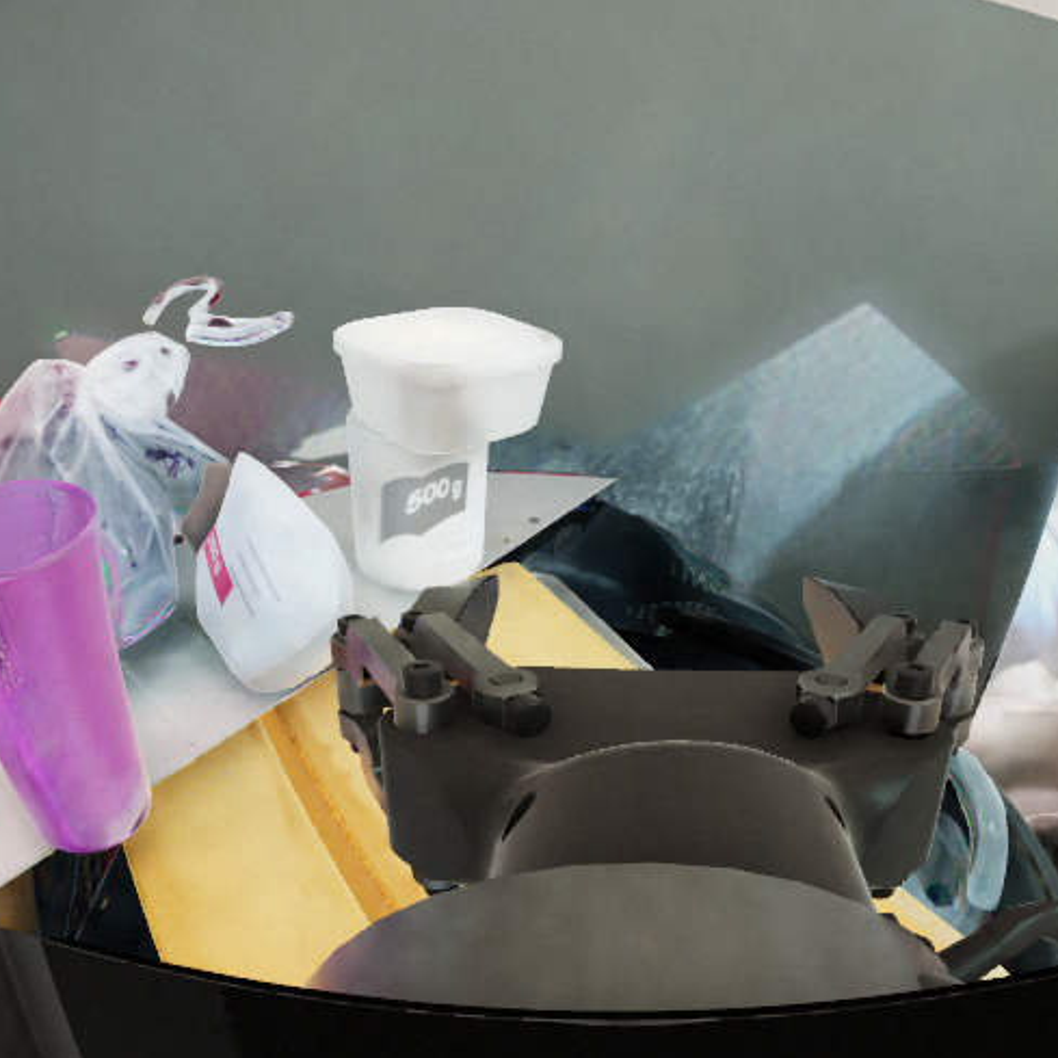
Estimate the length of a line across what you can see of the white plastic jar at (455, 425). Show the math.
Real size ≈ 18.2 cm
Opposite edges: (443, 307), (471, 573)
Size in the image = √((471 − 443)² + (573 − 307)²) = 267 px
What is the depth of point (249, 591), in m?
0.399
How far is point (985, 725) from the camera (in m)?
1.219
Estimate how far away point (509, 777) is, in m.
0.111
